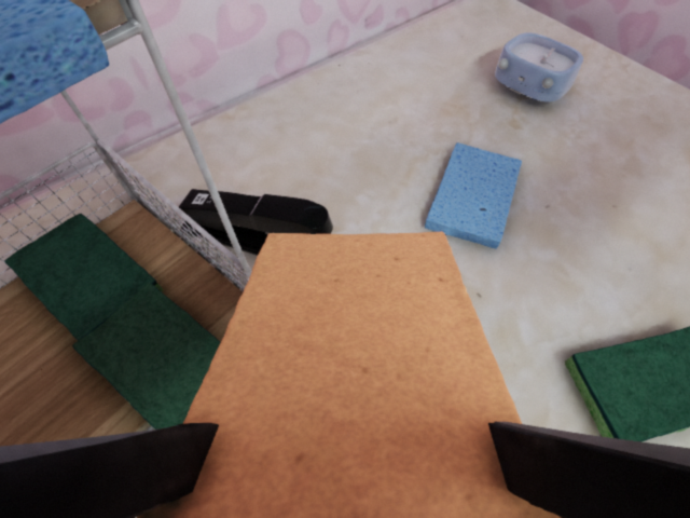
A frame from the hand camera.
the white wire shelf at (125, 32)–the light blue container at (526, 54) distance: 46.8 cm
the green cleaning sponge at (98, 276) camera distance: 34.8 cm
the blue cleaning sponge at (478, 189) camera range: 40.7 cm
